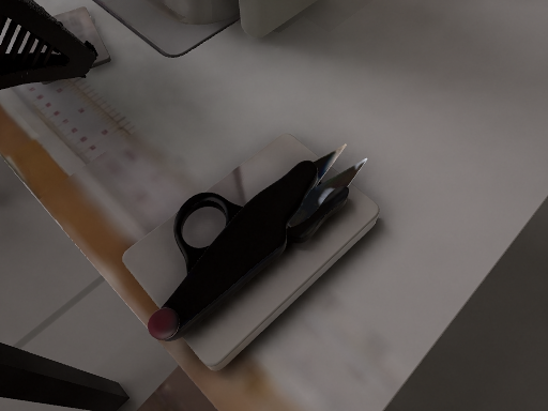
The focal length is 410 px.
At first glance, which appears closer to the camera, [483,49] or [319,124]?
[319,124]

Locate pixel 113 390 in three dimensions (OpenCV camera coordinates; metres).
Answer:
(-0.310, 0.358, 0.800)

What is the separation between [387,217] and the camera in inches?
8.58

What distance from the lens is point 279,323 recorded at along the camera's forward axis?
19.2 cm

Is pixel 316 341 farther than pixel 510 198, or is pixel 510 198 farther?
pixel 510 198

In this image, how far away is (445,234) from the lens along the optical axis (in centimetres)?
21.2

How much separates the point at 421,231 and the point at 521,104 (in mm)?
116

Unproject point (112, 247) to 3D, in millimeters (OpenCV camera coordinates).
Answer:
(-83, 22, 212)

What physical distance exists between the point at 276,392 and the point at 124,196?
130 millimetres

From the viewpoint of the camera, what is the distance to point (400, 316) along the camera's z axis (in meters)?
0.192

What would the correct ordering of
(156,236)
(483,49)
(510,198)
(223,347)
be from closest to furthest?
1. (223,347)
2. (156,236)
3. (510,198)
4. (483,49)

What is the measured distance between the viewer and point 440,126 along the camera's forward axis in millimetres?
248

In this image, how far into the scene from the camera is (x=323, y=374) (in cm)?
18.1

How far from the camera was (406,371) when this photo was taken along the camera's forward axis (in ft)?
0.592

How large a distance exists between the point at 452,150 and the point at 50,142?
23.7cm

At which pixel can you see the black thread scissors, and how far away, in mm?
[227, 257], 181 mm

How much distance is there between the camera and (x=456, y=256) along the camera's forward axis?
20.6cm

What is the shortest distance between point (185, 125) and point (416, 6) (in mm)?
194
